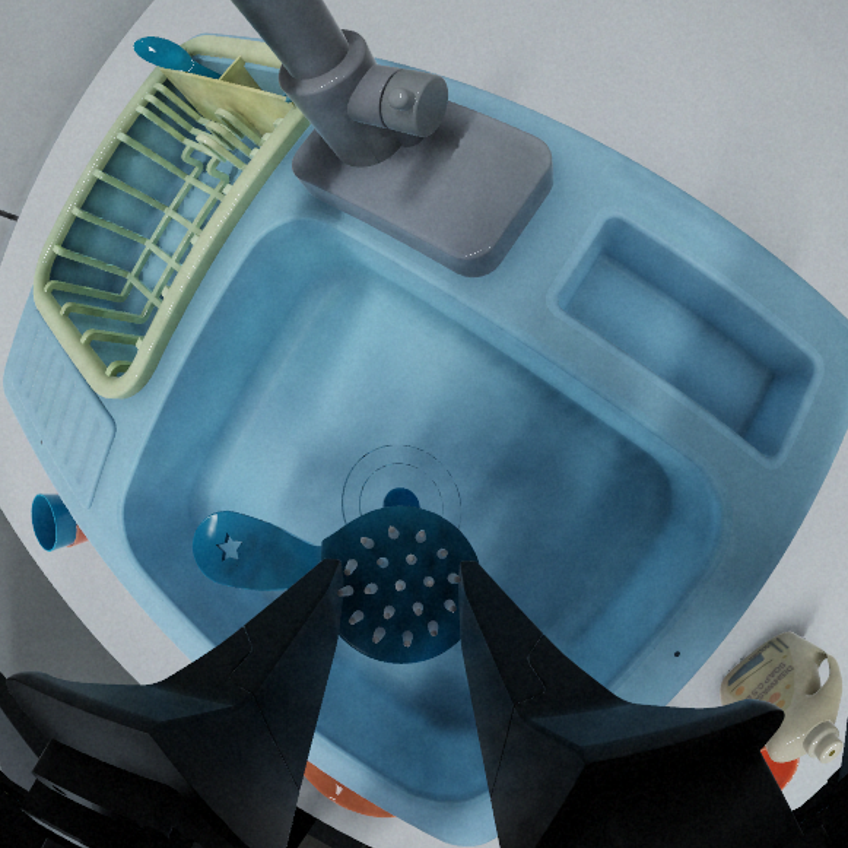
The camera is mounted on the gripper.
<question>Estimate the distance between the fingertips and the yellow dish rack @ (245, 97).</question>
<answer>21.0 cm</answer>
